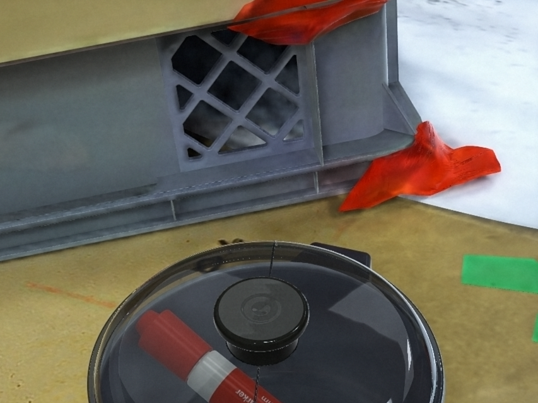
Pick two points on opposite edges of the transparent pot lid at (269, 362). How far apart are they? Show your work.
Actual size ≈ 12.1 cm
Edges: (88, 362), (442, 362)
Size in pixels = 442 − 88 = 354 px
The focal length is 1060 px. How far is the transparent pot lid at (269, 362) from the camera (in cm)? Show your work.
Depth = focal length × actual size ÷ size in pixels = 1060 × 12.1 ÷ 354 = 36.2 cm
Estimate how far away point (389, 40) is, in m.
0.56
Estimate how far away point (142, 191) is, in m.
0.54
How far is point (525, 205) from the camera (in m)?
0.52
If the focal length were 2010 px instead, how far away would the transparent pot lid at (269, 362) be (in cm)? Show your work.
Depth = focal length × actual size ÷ size in pixels = 2010 × 12.1 ÷ 354 = 68.7 cm
